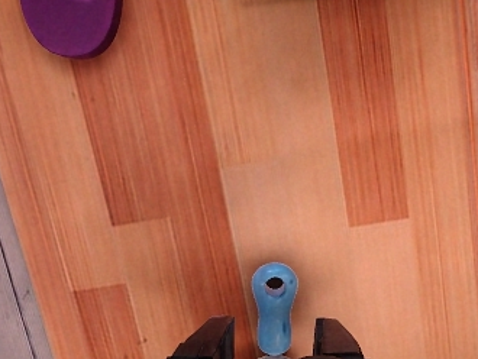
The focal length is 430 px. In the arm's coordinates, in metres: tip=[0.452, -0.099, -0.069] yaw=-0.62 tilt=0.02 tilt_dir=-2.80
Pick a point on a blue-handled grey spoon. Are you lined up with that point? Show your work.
Blue-handled grey spoon: at (270, 323)
Spot straight below the gripper: (274, 331)
Offset right in the image: about -0.002 m
Offset up in the image: about 0.005 m
Image right, in the arm's axes = (cos(yaw), sin(yaw)) = (cos(-0.62), sin(-0.62)) = (0.814, -0.581)
Image up, in the arm's axes = (-sin(yaw), cos(yaw)) = (0.581, 0.814)
Move = offset right * image right + offset up * image up = -0.002 * (0.814, -0.581) + 0.005 * (0.581, 0.814) = (0.001, 0.005) m
New position = tip + move = (0.452, -0.099) + (0.001, 0.005) = (0.453, -0.094) m
Length of the move = sqrt(0.001^2 + 0.005^2) = 0.005 m
Lined up (within 0.02 m)? 0.005 < 0.02, so yes
